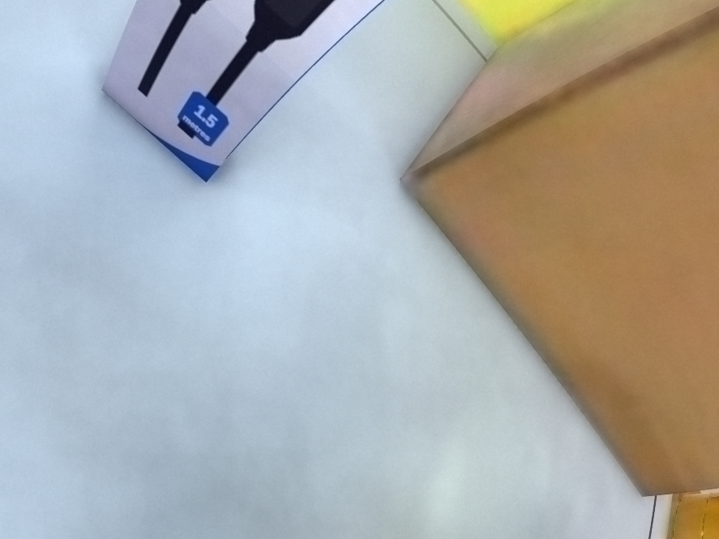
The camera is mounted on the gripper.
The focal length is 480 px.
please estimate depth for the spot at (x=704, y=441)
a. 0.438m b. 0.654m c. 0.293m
c.
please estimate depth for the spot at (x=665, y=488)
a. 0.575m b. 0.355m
b.
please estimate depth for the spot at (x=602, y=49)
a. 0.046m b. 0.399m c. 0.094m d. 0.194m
d.
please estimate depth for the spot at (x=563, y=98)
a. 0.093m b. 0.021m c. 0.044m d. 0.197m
d.
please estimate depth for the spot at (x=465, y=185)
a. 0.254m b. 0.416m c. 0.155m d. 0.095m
a.
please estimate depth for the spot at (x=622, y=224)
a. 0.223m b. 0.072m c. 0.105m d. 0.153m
a.
